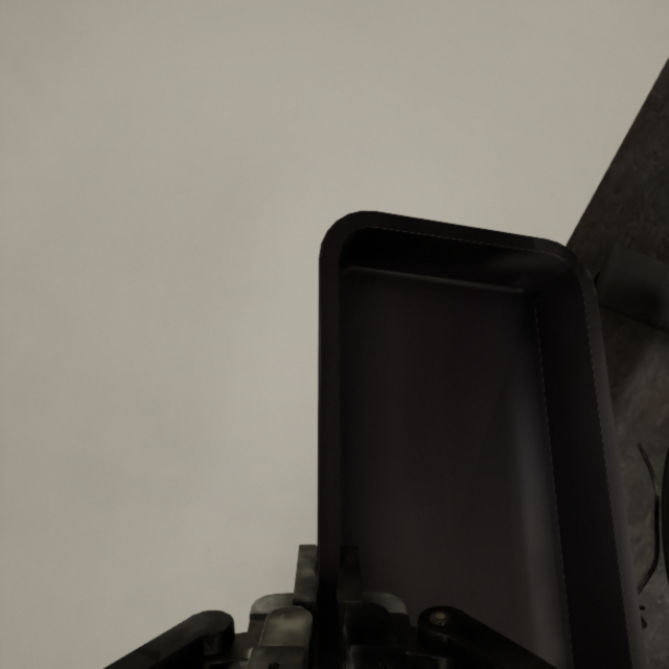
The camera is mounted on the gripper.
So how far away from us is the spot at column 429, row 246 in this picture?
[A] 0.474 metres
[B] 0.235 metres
B
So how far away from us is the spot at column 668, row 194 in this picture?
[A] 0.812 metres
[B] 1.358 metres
B
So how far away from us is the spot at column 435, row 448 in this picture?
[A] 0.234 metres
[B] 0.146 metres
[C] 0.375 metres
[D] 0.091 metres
A
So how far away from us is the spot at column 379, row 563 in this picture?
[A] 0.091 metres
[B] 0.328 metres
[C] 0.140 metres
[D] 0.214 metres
D
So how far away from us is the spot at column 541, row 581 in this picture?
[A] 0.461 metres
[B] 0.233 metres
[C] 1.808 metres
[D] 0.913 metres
B
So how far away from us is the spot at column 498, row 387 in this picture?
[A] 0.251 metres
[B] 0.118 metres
A
